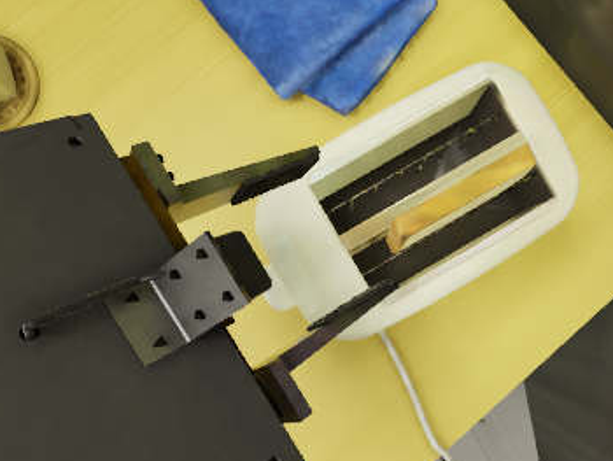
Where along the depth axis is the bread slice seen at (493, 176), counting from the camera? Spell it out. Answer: thirty-one centimetres
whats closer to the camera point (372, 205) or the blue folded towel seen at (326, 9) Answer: point (372, 205)
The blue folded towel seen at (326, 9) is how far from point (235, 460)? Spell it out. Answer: forty-five centimetres
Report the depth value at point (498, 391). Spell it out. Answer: forty-eight centimetres
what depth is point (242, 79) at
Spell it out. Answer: fifty-five centimetres
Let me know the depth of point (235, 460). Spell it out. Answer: eighteen centimetres
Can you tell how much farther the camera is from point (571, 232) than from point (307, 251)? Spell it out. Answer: fourteen centimetres
